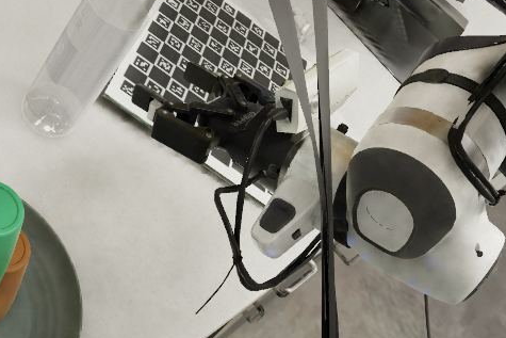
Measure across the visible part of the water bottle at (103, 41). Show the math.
Actual span ≈ 7.1 cm
Endpoints: (69, 19), (125, 56)
Apparent span = sqrt((125 - 69)^2 + (56 - 19)^2) = 67 px
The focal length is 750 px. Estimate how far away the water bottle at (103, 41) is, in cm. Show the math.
Distance from the camera = focal length * actual span / apparent span = 750 * 7.1 / 67 = 79.5 cm
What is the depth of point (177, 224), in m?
0.884
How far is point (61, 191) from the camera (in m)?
0.828
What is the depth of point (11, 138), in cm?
84.3
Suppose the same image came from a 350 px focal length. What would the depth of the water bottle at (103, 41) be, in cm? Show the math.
Distance from the camera = focal length * actual span / apparent span = 350 * 7.1 / 67 = 37.1 cm
